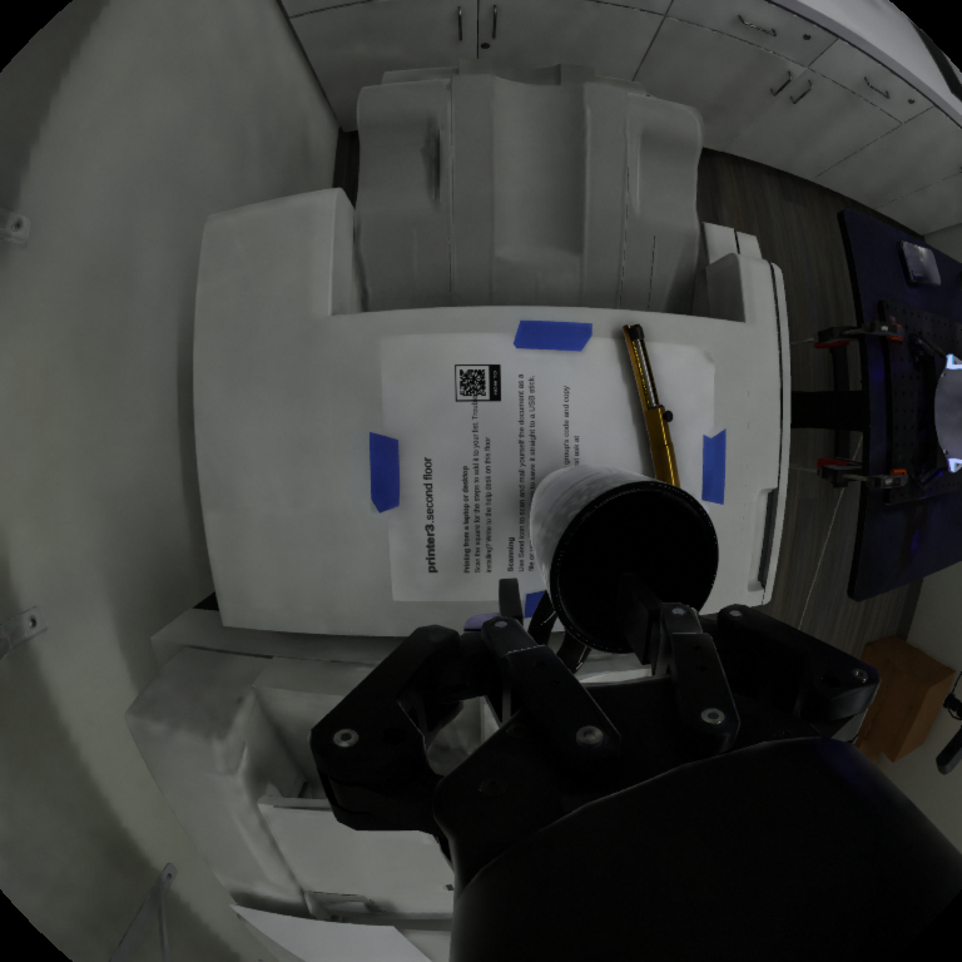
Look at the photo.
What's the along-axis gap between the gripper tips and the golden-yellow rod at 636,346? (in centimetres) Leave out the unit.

17.0

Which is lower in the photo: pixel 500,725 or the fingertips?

pixel 500,725

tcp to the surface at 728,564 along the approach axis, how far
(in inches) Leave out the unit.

7.2

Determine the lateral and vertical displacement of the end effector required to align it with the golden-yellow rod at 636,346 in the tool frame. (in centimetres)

right: 8.5, up: 12.8

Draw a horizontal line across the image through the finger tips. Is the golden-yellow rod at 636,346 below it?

no

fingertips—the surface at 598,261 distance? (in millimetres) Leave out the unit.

347

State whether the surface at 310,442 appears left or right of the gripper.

left

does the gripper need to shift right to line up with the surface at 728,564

yes

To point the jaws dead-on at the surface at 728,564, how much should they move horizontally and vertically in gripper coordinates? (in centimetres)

right: 19.5, down: 6.1

